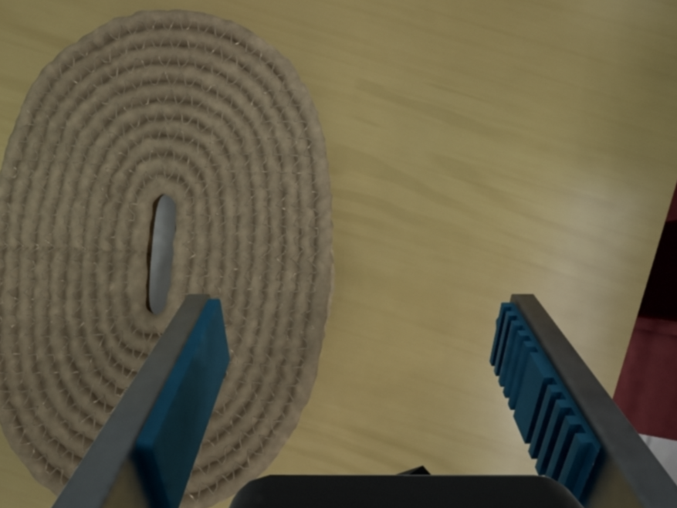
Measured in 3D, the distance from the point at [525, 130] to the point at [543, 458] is 251mm.
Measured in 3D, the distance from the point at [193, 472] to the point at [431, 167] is 223mm.
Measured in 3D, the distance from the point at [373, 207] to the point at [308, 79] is 96mm.
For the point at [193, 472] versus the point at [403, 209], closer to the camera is the point at [193, 472].
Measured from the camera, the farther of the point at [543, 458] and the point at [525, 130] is the point at [525, 130].
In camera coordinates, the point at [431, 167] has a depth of 291mm.
